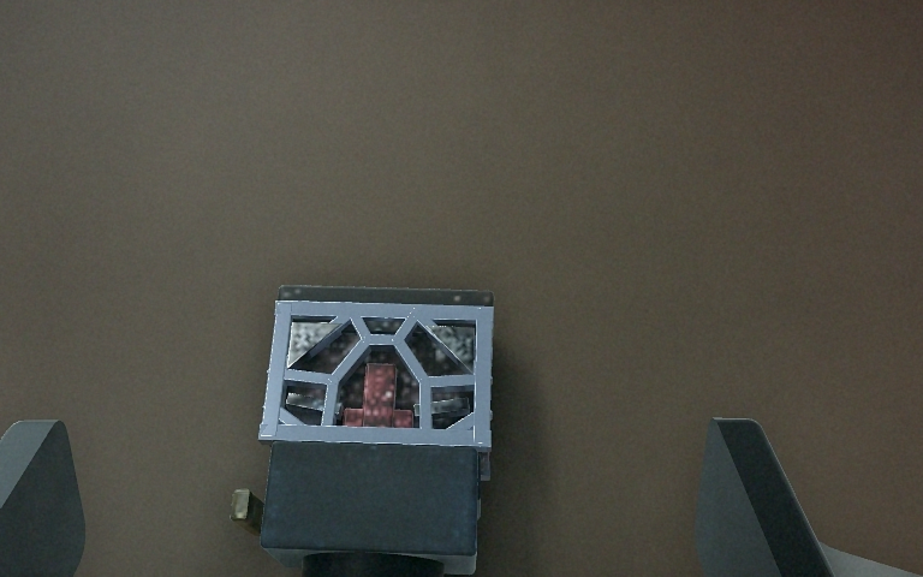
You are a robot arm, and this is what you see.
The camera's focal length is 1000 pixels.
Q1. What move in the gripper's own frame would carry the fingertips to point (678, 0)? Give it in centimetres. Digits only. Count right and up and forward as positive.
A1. [5.3, 4.7, 7.9]

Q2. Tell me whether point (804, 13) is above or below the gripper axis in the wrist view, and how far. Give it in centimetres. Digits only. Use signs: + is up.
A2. 4.5

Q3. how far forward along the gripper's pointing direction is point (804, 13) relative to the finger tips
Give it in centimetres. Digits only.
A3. 7.7

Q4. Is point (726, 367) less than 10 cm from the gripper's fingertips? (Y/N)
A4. Y

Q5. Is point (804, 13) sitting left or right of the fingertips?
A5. right

